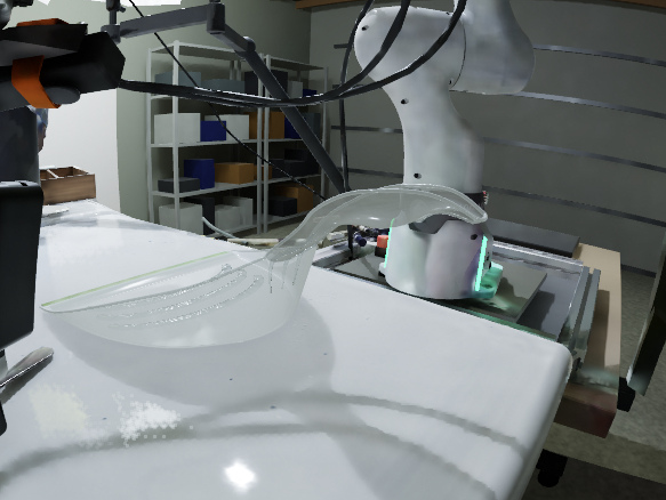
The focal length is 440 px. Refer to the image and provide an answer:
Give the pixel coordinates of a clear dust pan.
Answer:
(272,284)

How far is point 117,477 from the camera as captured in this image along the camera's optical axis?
0.144 m

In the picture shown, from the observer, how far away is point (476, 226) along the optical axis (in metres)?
0.566

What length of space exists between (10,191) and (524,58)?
1.920 feet

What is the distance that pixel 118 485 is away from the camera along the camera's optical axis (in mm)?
140

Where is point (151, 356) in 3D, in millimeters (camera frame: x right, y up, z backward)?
(-108, -62, -239)

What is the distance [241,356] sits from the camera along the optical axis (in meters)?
0.247

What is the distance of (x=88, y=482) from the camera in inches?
5.44

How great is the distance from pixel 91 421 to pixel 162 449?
4.3 centimetres

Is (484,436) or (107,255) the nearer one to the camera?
(484,436)

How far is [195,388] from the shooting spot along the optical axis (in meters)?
0.212

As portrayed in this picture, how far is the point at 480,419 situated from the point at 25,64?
28.7 centimetres

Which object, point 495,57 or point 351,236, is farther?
point 351,236

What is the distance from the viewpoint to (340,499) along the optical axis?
146mm

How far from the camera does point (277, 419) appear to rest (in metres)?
0.193

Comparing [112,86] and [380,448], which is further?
[112,86]

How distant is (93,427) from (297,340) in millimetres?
136

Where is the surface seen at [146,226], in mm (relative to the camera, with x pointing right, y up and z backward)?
(-254, 35, -561)
